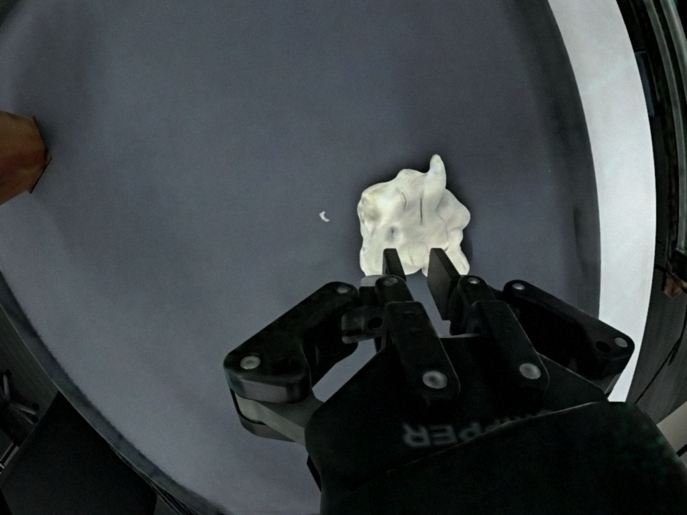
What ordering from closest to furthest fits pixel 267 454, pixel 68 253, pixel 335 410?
pixel 335 410
pixel 68 253
pixel 267 454

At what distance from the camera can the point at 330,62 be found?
16.9 cm

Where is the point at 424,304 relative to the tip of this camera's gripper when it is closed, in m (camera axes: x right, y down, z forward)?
(0.025, 0.031, 0.067)

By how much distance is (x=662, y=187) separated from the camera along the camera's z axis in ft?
2.720

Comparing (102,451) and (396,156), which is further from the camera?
(102,451)

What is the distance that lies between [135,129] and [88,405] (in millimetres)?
384

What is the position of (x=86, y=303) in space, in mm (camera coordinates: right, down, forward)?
(-258, 46, 246)

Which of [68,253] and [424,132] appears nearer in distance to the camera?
[424,132]

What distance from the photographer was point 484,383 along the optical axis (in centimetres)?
7.2

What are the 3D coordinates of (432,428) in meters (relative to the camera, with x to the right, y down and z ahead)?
(0.019, 0.037, 0.061)

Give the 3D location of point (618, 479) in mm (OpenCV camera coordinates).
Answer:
(32, 26, 21)

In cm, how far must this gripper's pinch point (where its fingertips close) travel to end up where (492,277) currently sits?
9.7

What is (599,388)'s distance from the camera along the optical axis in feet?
0.209

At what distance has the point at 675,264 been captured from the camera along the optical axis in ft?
0.857

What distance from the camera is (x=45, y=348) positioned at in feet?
0.913

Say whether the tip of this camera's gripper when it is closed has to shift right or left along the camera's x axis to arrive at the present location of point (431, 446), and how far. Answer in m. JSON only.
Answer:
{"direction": "left", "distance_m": 0.018}

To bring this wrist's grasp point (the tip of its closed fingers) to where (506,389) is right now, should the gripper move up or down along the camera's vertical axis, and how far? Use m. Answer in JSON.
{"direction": "down", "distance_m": 0.029}

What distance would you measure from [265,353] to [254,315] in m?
0.168

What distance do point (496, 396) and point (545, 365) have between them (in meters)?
0.023

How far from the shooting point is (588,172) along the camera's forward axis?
0.169m

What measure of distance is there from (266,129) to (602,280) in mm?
307

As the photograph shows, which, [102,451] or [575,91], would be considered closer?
[575,91]

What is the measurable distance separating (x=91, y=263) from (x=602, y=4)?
48.6 centimetres

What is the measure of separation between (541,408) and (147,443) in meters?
0.486

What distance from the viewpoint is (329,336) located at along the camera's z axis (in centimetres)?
12.1

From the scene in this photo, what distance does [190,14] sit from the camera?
0.152 meters

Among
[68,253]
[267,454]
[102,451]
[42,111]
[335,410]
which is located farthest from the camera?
[102,451]
